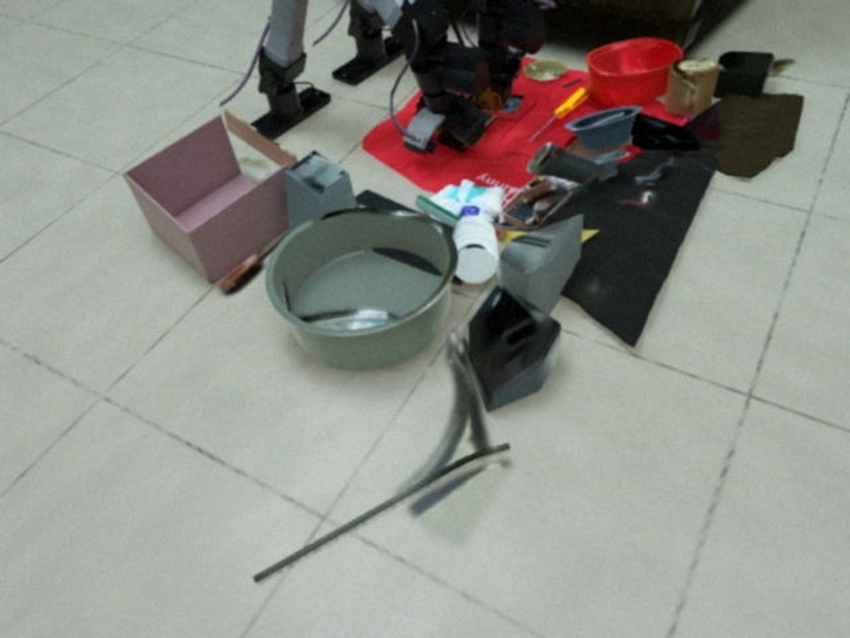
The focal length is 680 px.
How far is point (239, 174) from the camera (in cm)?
130.7
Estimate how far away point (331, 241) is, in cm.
108.8
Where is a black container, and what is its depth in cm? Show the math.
Pixel: (519, 356)
Opposite edges: (479, 392), (537, 307)
Apparent size = √((537 − 479)² + (392 − 307)²) = 103 px
True size ≈ 14.6 cm
Distance = focal length × true size / apparent size = 680 × 14.6 / 103 = 96.4 cm
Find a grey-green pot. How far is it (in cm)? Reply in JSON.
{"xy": [330, 254], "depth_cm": 110.6}
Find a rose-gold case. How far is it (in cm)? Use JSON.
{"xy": [515, 215], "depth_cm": 115.4}
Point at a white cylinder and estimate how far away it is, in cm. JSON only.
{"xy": [476, 245], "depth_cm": 100.0}
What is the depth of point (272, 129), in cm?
138.0
